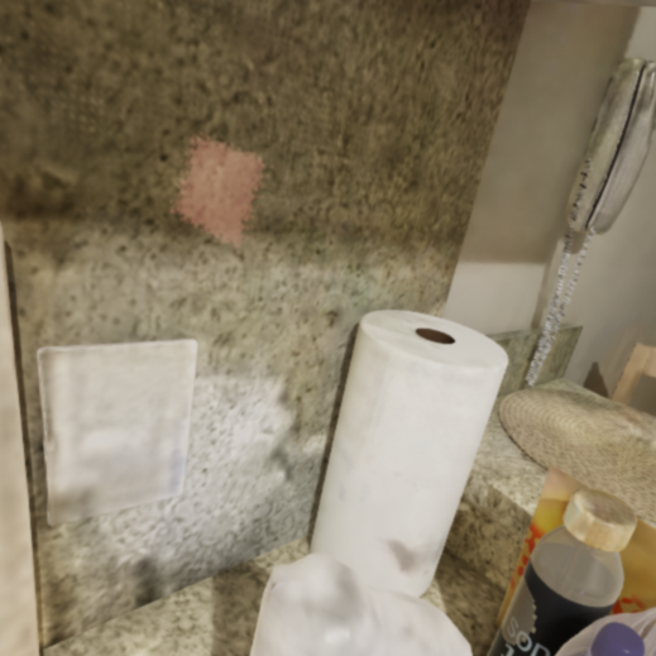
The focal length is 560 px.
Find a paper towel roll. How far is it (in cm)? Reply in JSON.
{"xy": [397, 392], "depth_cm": 48.9}
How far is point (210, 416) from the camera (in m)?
0.480
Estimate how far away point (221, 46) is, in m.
0.351
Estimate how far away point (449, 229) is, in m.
0.598
